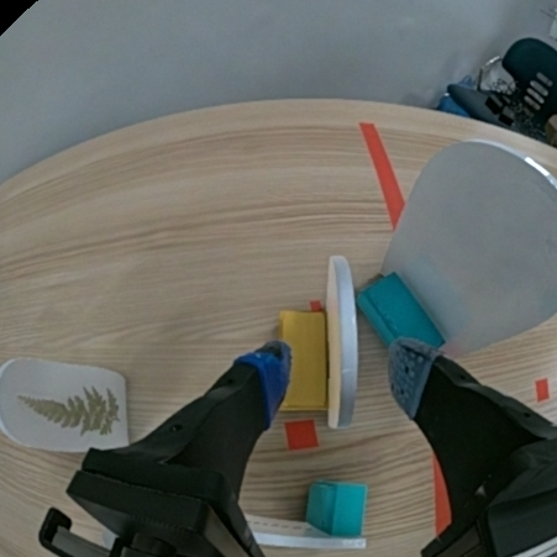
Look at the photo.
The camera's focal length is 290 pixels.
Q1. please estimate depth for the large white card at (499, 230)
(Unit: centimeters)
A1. 9.6 centimetres

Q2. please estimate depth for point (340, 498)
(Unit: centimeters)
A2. 11.9 centimetres

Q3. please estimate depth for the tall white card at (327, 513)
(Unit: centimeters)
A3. 11.5 centimetres

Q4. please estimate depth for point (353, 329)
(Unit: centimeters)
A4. 9.7 centimetres

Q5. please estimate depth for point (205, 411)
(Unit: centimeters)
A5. 5.8 centimetres

